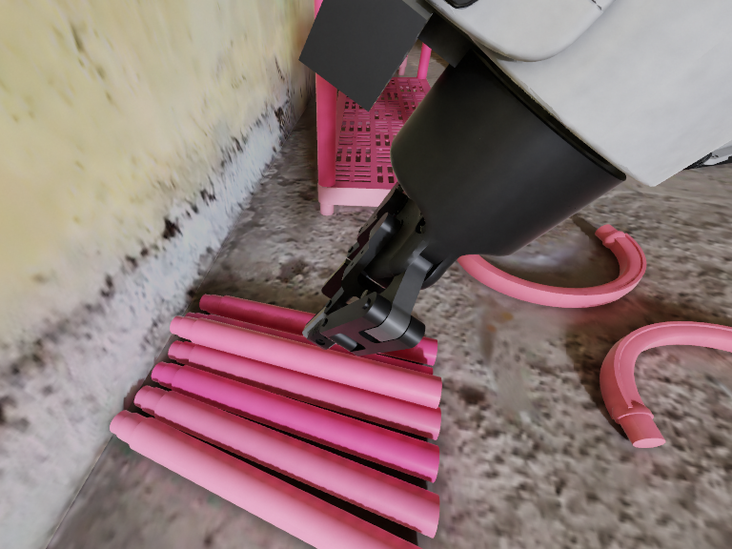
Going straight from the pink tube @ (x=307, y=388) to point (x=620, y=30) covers 259mm.
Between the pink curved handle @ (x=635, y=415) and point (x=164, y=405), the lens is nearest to point (x=164, y=405).
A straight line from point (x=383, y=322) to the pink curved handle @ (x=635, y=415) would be 270mm long.
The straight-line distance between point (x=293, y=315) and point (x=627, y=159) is 271mm.
